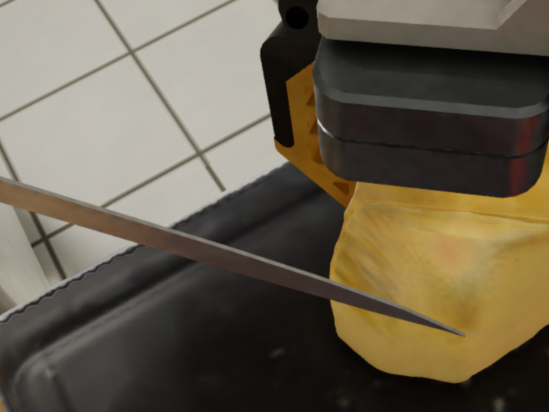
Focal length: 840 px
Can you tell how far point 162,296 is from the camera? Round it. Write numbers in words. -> thirty-one centimetres
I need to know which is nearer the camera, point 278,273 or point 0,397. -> point 278,273
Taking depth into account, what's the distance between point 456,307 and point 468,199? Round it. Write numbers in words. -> three centimetres
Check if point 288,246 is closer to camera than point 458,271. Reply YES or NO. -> NO
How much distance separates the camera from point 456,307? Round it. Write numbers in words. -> twenty-two centimetres
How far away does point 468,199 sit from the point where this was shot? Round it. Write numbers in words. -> twenty-one centimetres
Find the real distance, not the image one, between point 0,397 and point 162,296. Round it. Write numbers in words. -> seven centimetres
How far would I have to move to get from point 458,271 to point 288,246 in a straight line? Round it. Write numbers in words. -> eleven centimetres
